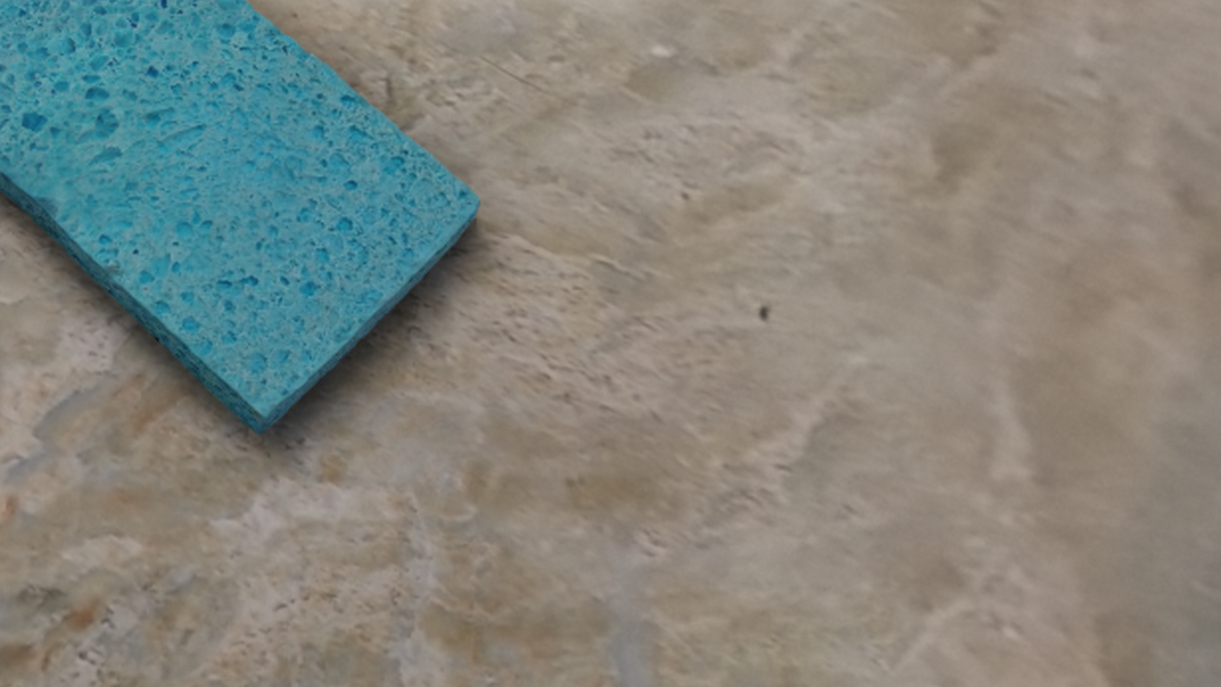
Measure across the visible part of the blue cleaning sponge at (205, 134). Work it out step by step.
Actual span: about 7.6 cm
Opposite edges: (81, 266), (295, 39)
Span in pixels = sqrt((295 - 81)^2 + (266 - 39)^2) = 312 px
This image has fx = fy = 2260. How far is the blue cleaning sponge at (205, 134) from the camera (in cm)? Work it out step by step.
Distance from the camera = focal length * actual span / span in pixels = 2260 * 7.6 / 312 = 55.1 cm
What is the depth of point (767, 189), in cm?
55.6
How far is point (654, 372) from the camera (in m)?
0.535
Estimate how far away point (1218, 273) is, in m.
0.553
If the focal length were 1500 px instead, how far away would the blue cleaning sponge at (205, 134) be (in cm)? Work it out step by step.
Distance from the camera = focal length * actual span / span in pixels = 1500 * 7.6 / 312 = 36.5 cm
